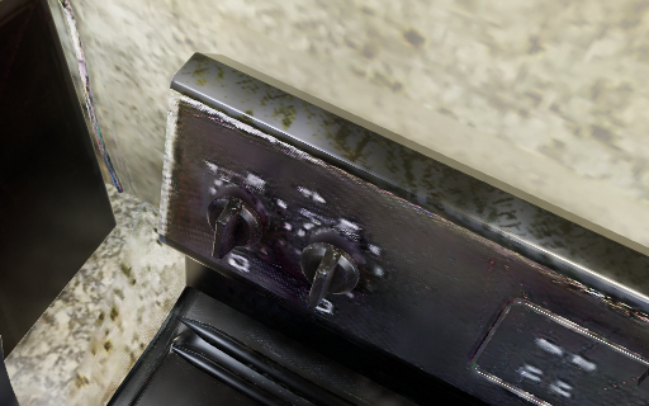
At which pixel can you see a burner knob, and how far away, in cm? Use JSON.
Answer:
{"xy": [240, 225], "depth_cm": 44.2}

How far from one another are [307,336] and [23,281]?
0.28m

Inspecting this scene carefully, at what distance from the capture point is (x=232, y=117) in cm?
42.0

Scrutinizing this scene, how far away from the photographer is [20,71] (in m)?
0.49

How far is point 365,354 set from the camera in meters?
0.58

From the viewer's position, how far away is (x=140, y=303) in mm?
704

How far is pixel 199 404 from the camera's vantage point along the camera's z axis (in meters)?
0.59

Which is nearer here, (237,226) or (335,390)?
(237,226)

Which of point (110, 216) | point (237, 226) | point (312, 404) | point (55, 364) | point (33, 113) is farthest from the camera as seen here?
point (110, 216)

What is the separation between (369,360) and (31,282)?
33.9cm

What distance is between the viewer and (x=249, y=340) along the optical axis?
2.025 ft

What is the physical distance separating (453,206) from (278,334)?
0.29m

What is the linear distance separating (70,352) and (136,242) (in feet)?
0.47

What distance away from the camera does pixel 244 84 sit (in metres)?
0.43

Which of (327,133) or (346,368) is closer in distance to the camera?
(327,133)

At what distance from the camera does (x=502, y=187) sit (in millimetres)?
417

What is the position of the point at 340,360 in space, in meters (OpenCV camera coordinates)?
(0.015, 0.152, 0.607)

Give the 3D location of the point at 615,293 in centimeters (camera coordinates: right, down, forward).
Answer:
(17.3, 5.4, 37.6)
